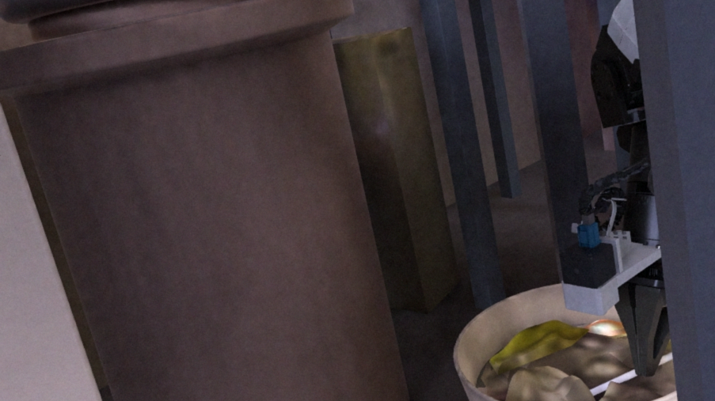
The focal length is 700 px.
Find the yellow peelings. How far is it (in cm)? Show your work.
Location: (520, 351)
Opposite edges: (490, 360), (574, 326)
Span in the image = √((574 − 490)² + (360 − 326)²) = 91 px
True span ≈ 8.8 cm
Distance = focal length × true span / span in the image = 700 × 8.8 / 91 = 67.7 cm
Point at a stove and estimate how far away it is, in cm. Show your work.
Location: (263, 363)
Opposite edges: (65, 256), (368, 213)
Span in the image = √((368 − 65)² + (256 − 213)²) = 306 px
True span ≈ 27.5 cm
Distance = focal length × true span / span in the image = 700 × 27.5 / 306 = 62.9 cm
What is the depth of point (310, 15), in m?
0.580
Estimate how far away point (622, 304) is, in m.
0.560
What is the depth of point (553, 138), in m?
0.743
